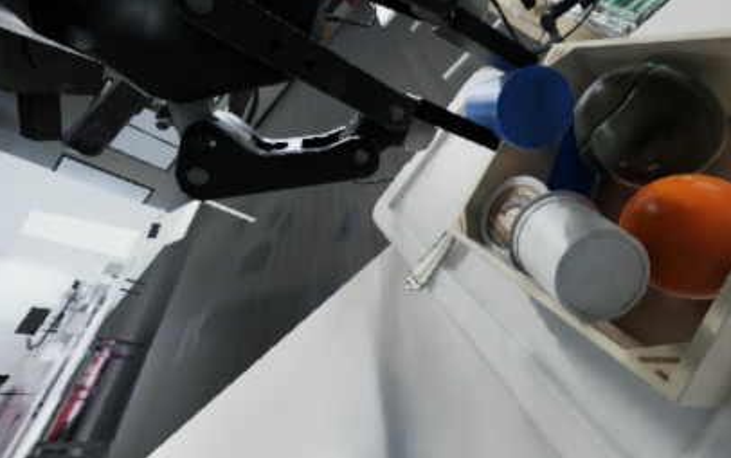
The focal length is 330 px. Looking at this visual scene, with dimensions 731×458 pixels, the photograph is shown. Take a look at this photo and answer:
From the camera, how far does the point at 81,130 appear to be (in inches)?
18.18

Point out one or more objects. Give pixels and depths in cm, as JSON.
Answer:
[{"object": "dark toy fruit", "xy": [668, 127], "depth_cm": 10.8}]

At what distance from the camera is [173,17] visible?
0.096 meters

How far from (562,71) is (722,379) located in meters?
0.165

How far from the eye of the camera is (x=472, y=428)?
319 mm

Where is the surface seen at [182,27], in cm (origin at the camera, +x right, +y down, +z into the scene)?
(-4.3, -5.3, 9.7)

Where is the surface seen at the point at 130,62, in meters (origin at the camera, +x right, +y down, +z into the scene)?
(-0.055, -0.044, 0.101)

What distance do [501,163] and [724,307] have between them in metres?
0.128

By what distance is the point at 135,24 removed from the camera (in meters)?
0.096

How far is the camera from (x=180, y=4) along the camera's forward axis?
90mm

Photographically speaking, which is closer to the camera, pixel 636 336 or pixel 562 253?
pixel 562 253

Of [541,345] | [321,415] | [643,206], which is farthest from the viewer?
[321,415]

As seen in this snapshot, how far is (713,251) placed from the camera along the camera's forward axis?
0.292 feet

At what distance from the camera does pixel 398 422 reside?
1.306 ft

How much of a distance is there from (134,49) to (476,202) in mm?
159

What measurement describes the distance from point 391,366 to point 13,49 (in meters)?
0.409

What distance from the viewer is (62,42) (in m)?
0.099

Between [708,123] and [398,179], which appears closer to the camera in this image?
[708,123]
